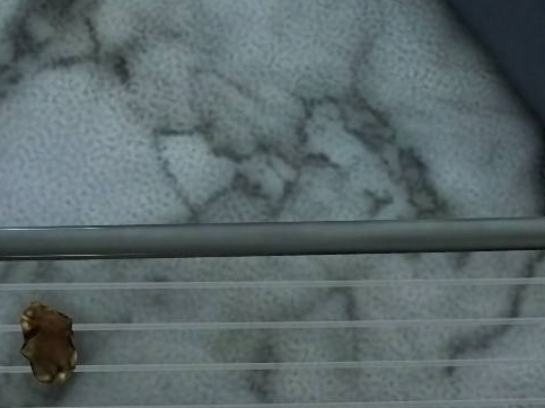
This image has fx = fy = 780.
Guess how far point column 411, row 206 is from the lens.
Approximately 19.2 cm.
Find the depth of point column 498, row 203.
Approximately 19.4 cm.
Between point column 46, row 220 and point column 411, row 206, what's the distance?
Approximately 8.8 cm.
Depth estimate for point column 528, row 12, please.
Approximately 17.0 cm.
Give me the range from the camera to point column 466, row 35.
Approximately 19.5 cm.
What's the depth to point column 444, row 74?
Approximately 19.4 cm.
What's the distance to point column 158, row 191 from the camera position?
Approximately 18.8 cm.
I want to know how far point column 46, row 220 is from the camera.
Approximately 18.6 cm.
